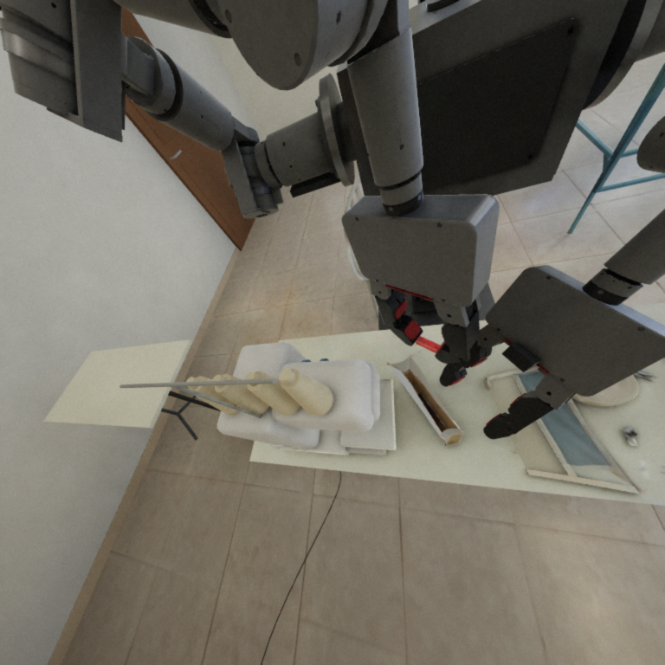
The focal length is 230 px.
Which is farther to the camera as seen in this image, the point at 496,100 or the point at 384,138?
the point at 496,100

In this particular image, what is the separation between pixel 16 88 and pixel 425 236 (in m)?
0.410

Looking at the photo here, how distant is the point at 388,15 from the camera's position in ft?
0.488

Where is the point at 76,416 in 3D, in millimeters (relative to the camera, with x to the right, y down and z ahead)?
(-1167, 385, 1043)

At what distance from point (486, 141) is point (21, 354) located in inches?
83.14

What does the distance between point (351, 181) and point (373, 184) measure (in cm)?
7.1

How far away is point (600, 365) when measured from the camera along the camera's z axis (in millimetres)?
301

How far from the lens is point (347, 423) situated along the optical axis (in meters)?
0.361

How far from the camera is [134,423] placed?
89.4cm

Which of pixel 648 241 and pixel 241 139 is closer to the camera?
pixel 648 241

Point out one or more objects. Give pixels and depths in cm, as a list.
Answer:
- white sewing machine [350,416]: 35.2 cm

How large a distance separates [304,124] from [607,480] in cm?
84.0

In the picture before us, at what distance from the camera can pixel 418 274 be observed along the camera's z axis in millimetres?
290

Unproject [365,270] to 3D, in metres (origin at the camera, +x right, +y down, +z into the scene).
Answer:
(0.053, -0.099, 0.367)

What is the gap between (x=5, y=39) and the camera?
0.640 feet

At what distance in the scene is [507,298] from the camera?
0.381 metres

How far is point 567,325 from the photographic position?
32.2 centimetres

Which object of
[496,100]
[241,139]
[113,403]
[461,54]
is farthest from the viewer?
[113,403]
